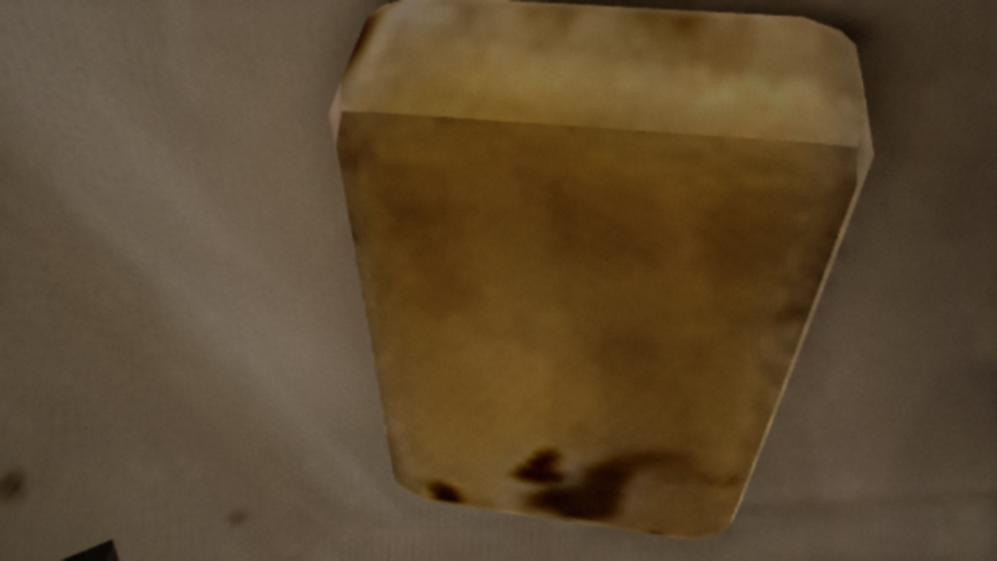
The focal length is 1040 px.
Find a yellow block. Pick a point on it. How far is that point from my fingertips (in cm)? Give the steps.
Where the fingertips would meet: pixel (587, 482), depth ≈ 11.4 cm
Yellow block: pixel (517, 270), depth ≈ 11.5 cm
Forward = object depth − fingertip depth = 11.5 − 11.4 = 0.1 cm
Right of the fingertips ≈ -0.8 cm
Down from the fingertips ≈ -2.3 cm
Straight-line distance = √(forward² + right² + down²) = √(0.1² + (-0.8)² + (-2.3)²) = 2.4 cm
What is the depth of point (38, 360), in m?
0.178
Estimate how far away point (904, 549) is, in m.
0.187
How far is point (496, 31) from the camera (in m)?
0.110
